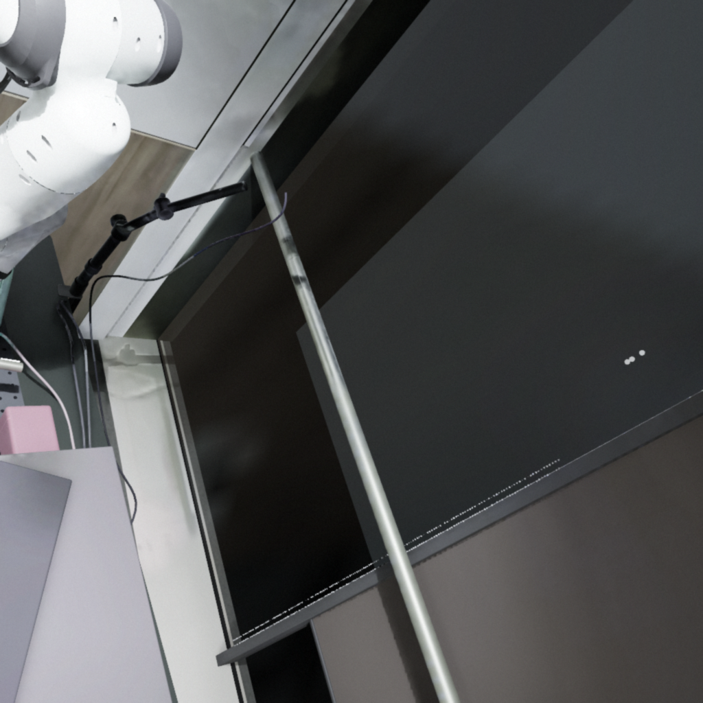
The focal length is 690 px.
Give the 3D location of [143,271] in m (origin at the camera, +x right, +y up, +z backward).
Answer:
(-0.631, 0.242, -2.096)

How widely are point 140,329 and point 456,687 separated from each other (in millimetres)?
1569

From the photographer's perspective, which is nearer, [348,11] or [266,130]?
[348,11]

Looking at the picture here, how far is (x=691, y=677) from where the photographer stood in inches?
41.86

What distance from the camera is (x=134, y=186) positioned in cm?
178.9

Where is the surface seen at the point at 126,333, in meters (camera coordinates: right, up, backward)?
(-0.776, 0.063, -2.389)

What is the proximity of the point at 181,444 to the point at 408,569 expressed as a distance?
117.4 centimetres

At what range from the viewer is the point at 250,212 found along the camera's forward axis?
6.730 feet

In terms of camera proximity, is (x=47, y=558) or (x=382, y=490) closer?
(x=47, y=558)

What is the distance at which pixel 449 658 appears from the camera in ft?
4.61

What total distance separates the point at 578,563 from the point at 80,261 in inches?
60.13

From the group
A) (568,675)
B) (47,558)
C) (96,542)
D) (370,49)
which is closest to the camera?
(47,558)

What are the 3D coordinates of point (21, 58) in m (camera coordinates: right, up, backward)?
(-0.320, 0.284, -0.672)

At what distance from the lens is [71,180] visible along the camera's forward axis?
0.78 metres

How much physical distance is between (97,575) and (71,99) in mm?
666

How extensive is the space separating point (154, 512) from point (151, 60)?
1619 mm

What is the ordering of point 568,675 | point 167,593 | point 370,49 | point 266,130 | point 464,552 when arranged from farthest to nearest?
point 167,593 → point 266,130 → point 370,49 → point 464,552 → point 568,675

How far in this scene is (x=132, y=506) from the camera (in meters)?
2.08

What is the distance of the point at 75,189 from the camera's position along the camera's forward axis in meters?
0.81

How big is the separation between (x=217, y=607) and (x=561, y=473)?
1271 millimetres

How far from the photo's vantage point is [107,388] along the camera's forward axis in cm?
225.2

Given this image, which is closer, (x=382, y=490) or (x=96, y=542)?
(x=96, y=542)

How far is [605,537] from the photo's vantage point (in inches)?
46.44
